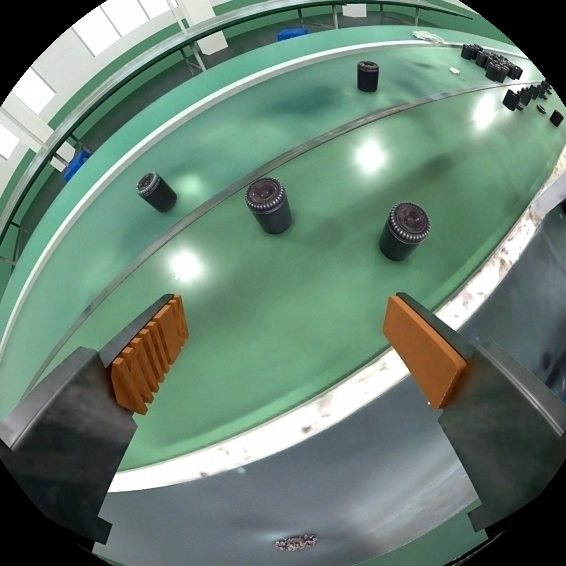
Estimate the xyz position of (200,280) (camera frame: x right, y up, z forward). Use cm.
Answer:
(-14.9, 0.4, 39.7)

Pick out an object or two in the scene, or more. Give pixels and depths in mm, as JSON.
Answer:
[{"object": "dark cylinder", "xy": [258, 197], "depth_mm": 321}, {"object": "capped black cylinder", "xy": [395, 235], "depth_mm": 272}]

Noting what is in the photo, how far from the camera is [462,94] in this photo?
419mm

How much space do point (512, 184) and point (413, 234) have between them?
17.21 inches

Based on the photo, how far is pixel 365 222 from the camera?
0.366 m

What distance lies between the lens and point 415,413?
25.4 cm

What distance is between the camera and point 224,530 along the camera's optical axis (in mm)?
239

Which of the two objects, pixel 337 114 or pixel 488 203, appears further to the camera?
pixel 337 114

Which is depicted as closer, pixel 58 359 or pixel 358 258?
pixel 358 258

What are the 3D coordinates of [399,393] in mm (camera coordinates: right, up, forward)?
(163, -156, 268)

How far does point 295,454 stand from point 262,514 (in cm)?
15.0

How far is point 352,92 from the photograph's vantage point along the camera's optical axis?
1.551ft

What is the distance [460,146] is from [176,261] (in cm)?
70.9

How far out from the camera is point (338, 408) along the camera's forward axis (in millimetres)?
277

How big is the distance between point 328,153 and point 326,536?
0.732 m

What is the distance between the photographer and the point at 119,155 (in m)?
0.578

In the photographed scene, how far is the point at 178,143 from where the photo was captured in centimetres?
53.6

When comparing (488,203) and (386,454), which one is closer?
(386,454)
